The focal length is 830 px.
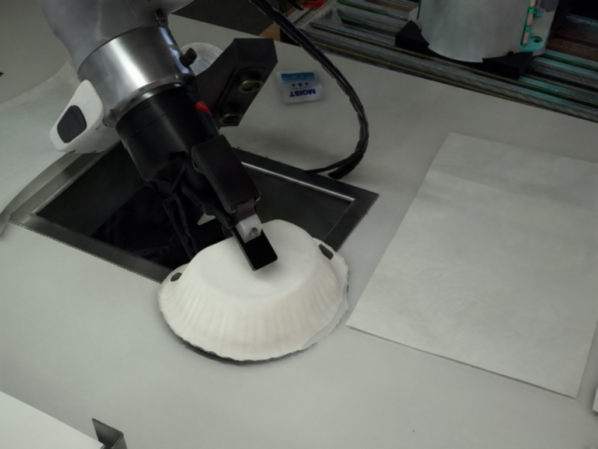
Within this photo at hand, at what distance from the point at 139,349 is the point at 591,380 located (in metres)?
0.342

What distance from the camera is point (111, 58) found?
662mm

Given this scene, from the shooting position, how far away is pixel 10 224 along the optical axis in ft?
2.500

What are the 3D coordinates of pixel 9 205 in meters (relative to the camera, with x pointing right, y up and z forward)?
(-0.271, 0.018, 0.782)

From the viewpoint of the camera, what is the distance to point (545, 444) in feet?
1.893

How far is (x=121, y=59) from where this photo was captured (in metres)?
0.661

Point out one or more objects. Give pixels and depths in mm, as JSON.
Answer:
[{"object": "paper bowl", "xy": [250, 328], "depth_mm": 634}, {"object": "white paper sheet", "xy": [500, 277], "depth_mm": 693}]

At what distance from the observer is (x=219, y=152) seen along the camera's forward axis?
63.0 cm

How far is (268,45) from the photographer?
0.688 m

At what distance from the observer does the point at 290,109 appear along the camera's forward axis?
34.92 inches

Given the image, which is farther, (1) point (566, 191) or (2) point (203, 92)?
(1) point (566, 191)

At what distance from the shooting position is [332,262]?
71.2cm

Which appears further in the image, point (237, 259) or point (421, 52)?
point (421, 52)

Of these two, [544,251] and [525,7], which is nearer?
[544,251]

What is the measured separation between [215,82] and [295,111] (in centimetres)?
19.8

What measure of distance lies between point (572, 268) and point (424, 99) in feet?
0.904

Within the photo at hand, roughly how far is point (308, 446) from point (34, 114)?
1.644 feet

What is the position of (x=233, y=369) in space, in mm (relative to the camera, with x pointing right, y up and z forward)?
(-49, -110, 632)
